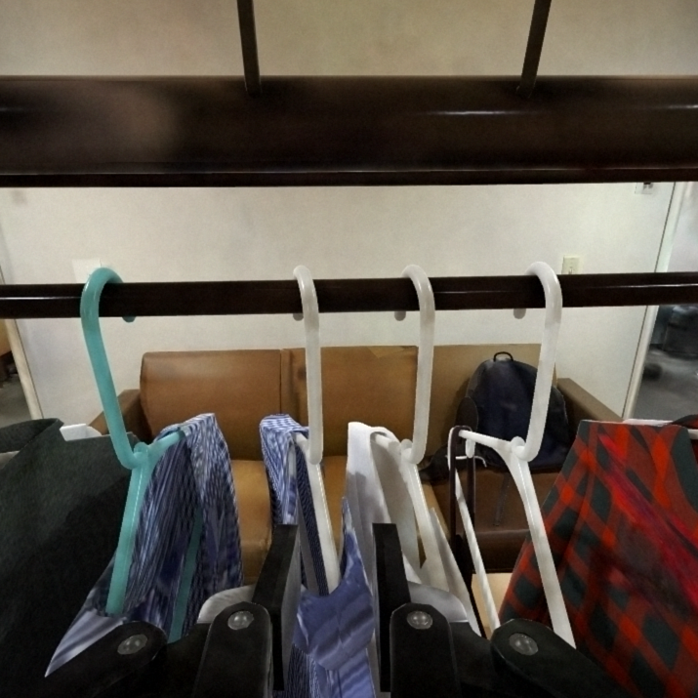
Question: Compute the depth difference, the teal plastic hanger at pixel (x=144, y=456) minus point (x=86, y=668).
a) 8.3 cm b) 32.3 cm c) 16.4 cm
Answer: c

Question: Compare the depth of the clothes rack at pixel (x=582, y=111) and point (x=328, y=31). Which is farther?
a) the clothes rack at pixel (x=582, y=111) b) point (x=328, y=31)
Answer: b

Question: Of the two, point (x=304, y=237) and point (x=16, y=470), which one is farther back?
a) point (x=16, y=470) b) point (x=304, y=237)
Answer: b

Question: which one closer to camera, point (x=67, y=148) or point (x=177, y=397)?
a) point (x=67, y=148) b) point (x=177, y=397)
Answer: a

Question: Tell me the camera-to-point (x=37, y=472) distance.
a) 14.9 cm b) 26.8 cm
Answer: b

